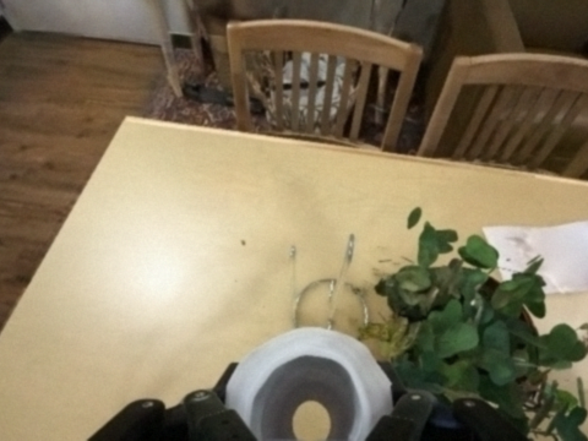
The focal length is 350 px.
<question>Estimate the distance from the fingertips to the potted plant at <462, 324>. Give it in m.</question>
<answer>0.279 meters</answer>
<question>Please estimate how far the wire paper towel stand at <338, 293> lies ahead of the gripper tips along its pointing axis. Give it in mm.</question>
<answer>272 millimeters</answer>
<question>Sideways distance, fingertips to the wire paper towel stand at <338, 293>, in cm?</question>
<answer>Right by 3.6 centimeters</answer>
